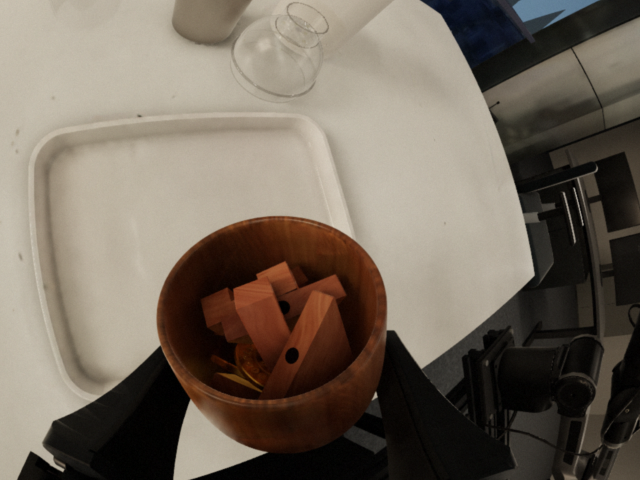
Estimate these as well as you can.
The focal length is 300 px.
Next, the distance between the spot at pixel (122, 72) and the notched wooden stick at (262, 303). -> 9.0 in.
Please compute the straight-line distance between the clear dome cap at (275, 45) and the spot at pixel (301, 171). -> 4.3 in.
Find the depth of the notched wooden stick at (262, 303). -> 3.3 in.
Next: depth of the spot at pixel (122, 72) minus depth of the spot at pixel (445, 423). -> 4.4 in.
